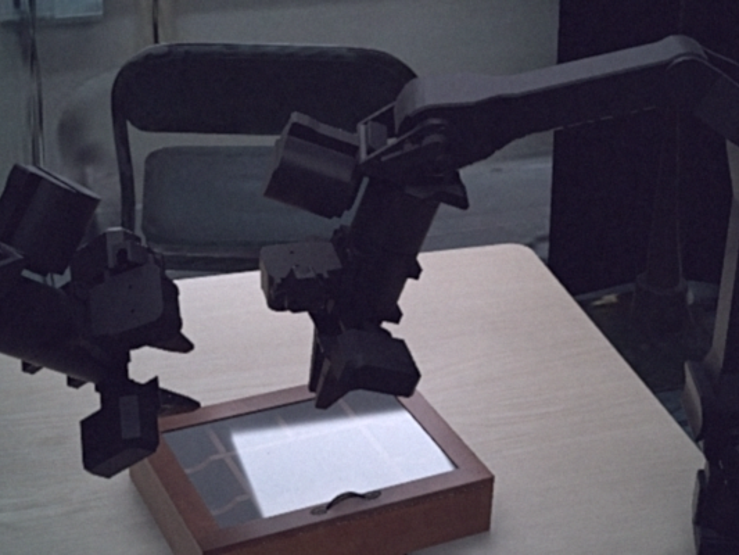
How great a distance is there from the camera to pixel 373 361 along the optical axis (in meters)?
1.157

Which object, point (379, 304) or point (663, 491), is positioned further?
point (663, 491)

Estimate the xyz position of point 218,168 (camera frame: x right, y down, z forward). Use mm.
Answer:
(-239, -172, 2521)

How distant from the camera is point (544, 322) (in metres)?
1.689

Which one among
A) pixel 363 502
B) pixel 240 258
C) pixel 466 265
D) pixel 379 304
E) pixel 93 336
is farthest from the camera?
pixel 240 258

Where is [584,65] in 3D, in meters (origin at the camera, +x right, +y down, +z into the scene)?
(0.157, -0.154, 1.155)

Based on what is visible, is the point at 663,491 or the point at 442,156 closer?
the point at 442,156

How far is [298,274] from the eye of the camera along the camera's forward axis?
45.95 inches

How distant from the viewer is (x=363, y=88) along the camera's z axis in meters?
2.182

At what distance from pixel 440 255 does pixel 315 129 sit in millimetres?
670

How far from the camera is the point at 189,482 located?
1.317 metres

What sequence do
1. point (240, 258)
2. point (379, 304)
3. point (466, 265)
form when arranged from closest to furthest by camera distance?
point (379, 304) < point (466, 265) < point (240, 258)

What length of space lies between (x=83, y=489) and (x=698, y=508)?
0.532m

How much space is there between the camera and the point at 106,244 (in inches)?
47.33

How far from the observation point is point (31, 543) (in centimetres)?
133.1

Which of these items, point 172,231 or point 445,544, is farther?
point 172,231

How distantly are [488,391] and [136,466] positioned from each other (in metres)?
0.370

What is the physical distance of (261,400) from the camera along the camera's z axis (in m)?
1.430

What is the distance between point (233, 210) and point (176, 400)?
1218 mm

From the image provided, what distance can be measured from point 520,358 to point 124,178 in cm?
82.5

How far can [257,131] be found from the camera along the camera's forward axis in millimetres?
2209

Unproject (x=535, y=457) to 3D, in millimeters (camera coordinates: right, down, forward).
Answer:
(154, 166, 1468)

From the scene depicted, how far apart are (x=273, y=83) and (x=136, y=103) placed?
191 millimetres
